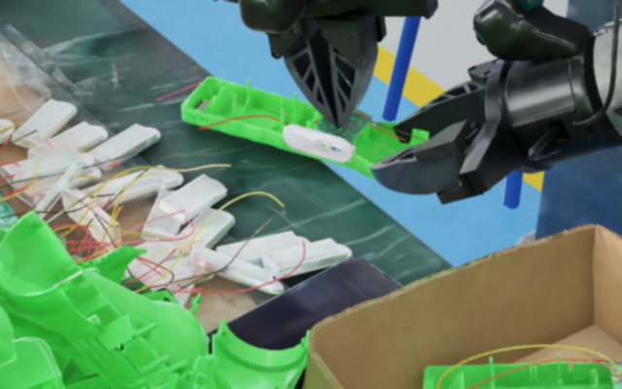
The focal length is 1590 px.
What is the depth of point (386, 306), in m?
0.829
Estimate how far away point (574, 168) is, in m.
1.112
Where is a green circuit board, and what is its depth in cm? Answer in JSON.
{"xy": [362, 122], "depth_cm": 105.1}
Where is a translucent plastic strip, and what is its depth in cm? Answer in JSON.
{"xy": [53, 194], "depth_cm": 97.1}
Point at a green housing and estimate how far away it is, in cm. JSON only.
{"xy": [31, 278], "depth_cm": 70.7}
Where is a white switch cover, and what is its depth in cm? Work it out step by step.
Location: (299, 140)
Edges: (282, 133), (352, 153)
Span in the image = sqrt((352 - 282)^2 + (153 - 133)^2) = 73 px
Real span ≈ 5.0 cm
Depth = focal length * real span / span in the image = 1590 * 5.0 / 73 = 108.9 cm
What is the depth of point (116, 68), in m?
1.144
